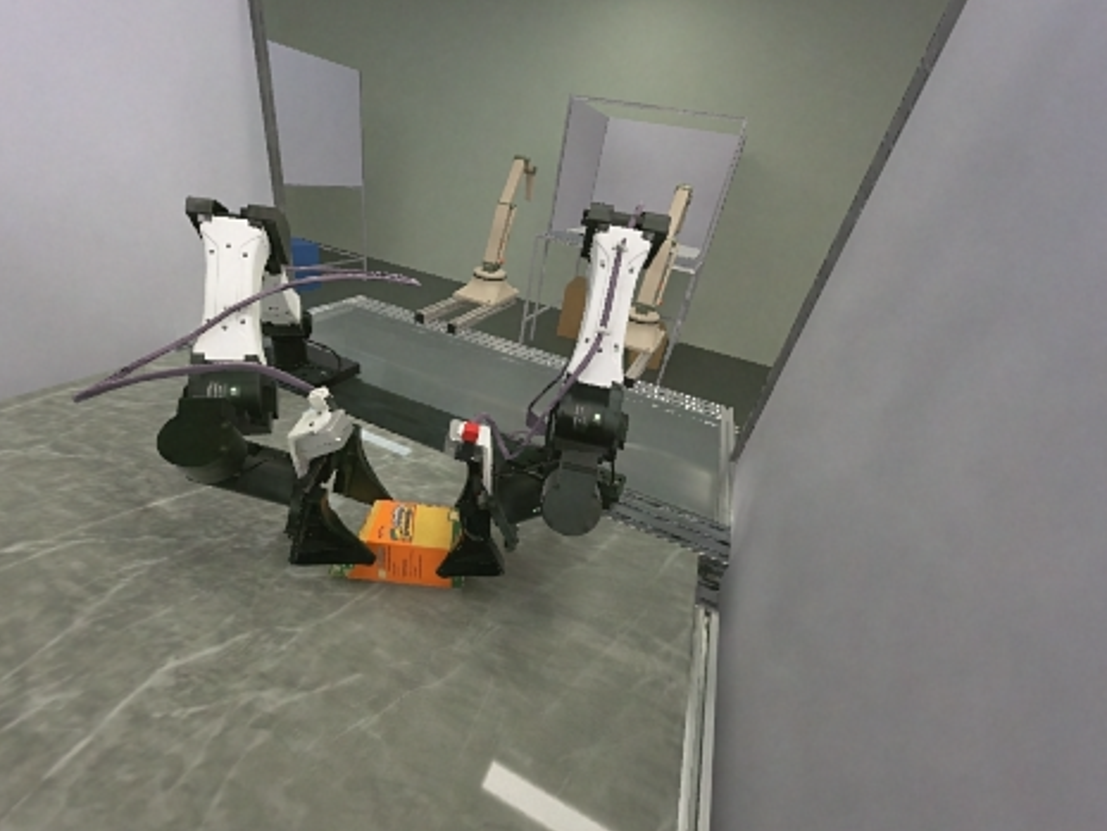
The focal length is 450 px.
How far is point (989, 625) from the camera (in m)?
0.198
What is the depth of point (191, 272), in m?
0.969
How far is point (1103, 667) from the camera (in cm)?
15.0
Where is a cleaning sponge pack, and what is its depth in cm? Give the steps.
Position in the image: (396, 527)
Edge pixels: (395, 583), (403, 502)
Apparent span = sqrt((403 - 395)^2 + (583 - 502)^2) = 81 px
Actual span: about 9.4 cm
Distance from the camera = focal length * actual span / apparent span = 450 * 9.4 / 81 = 52.2 cm
